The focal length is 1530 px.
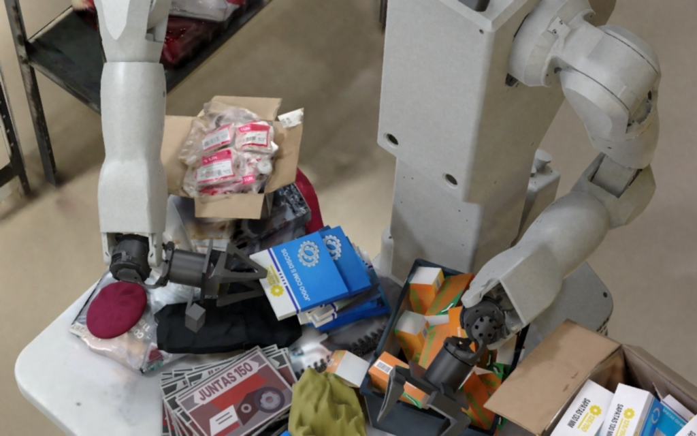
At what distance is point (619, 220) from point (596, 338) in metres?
0.250

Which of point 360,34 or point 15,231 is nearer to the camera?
point 15,231

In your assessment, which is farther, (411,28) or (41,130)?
(41,130)

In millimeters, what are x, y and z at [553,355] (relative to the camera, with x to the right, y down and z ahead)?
(314, 211, 2334)

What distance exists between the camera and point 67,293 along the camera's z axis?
353.9 cm

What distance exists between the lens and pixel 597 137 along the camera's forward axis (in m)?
2.323

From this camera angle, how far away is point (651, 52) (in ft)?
7.076

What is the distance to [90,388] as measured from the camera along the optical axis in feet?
8.453

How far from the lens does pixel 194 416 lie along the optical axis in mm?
2452

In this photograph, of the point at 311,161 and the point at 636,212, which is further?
the point at 311,161

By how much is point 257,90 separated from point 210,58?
562 mm

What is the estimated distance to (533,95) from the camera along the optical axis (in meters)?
2.386

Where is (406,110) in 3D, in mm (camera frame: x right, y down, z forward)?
(90, -167, 2357)

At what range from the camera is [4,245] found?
360.8cm

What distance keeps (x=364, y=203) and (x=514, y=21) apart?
1.607 m

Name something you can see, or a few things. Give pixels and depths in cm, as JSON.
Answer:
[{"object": "flat packet", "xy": [267, 394], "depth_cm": 247.8}, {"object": "flat parts box", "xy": [305, 283], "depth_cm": 250.1}]

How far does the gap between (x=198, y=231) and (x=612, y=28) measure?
828 millimetres

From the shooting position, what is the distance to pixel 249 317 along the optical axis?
8.517 ft
